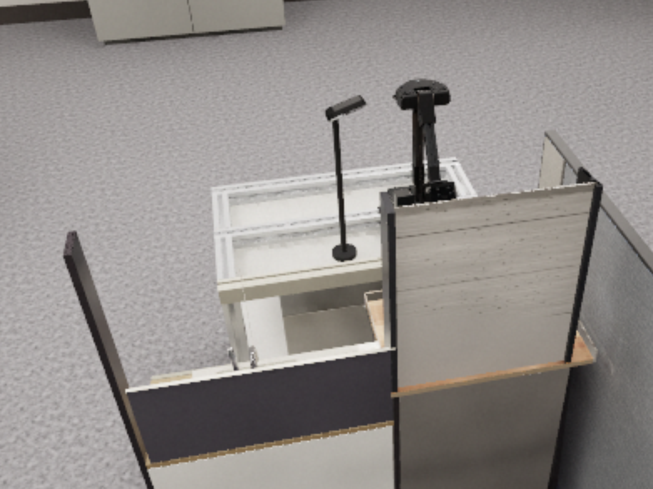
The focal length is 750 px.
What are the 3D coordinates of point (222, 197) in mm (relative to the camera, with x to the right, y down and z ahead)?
(-259, -118, 1959)

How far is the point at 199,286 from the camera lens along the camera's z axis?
252.5 centimetres

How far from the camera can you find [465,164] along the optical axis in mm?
3047

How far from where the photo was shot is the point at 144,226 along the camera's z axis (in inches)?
111.50

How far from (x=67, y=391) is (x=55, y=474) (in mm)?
290

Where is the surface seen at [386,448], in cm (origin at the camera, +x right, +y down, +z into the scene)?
(12.0, 40.2, 146.6)

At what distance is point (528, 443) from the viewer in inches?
60.20

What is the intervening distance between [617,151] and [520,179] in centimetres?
48.6

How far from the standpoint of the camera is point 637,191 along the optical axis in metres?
2.81

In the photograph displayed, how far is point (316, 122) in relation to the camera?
3414 mm

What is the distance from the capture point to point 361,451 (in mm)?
1460

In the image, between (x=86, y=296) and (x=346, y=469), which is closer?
(x=86, y=296)

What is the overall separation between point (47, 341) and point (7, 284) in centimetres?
35.8

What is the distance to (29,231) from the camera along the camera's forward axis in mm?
2854

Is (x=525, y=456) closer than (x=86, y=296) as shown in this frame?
No

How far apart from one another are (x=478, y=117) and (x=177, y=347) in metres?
1.79

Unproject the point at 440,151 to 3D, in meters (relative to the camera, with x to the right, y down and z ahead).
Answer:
(0.481, -0.393, 3.147)

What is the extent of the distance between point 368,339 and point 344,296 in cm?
13.8

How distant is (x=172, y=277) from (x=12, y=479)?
830 millimetres

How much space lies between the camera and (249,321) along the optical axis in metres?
2.08
